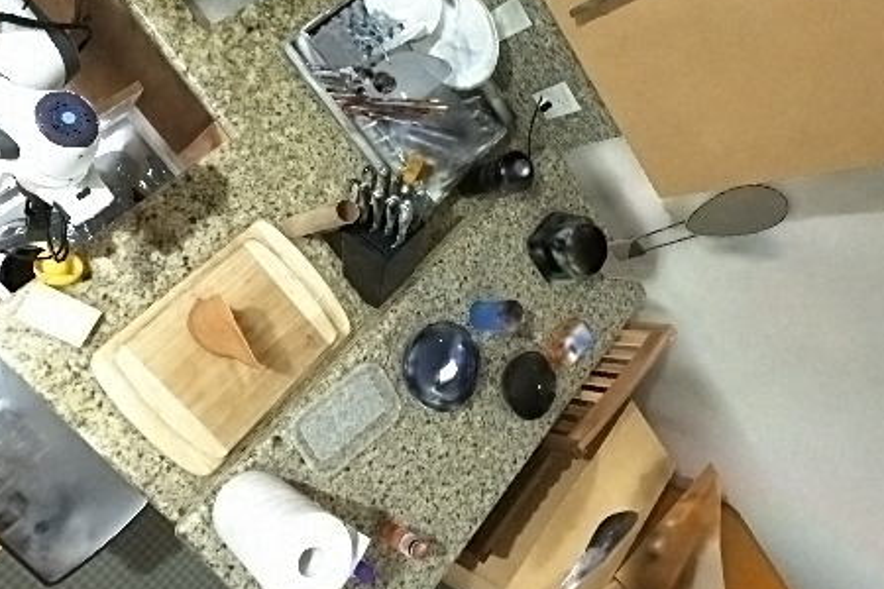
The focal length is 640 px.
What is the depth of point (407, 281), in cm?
147.0
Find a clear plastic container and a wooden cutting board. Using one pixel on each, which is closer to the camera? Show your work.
Clear plastic container: pixel (362, 395), depth ≈ 129.9 cm
Wooden cutting board: pixel (99, 360), depth ≈ 114.1 cm
Depths: 114.1 < 129.9
Answer: wooden cutting board
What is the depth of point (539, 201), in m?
1.59
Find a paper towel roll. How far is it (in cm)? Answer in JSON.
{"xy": [289, 560], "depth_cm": 91.3}
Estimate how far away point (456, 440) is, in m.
1.41
